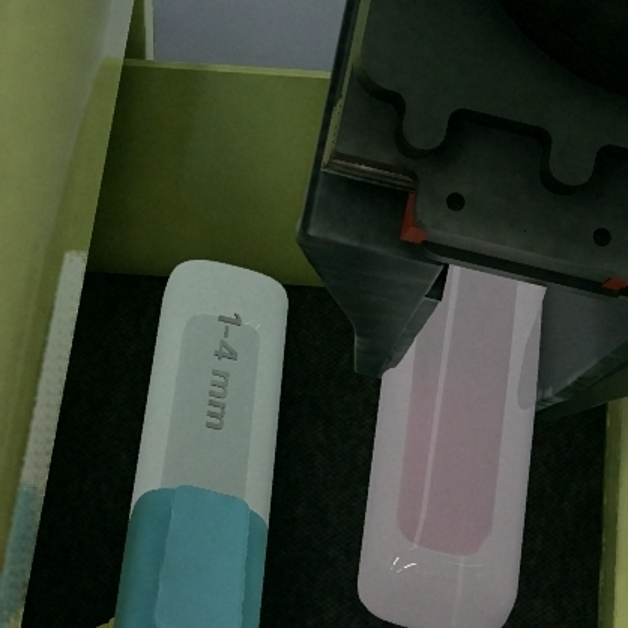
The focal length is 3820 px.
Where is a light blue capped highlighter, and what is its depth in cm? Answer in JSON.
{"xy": [199, 418], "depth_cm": 66.3}
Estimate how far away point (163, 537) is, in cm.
63.4
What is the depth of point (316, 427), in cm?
69.8
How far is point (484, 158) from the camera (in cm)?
50.1
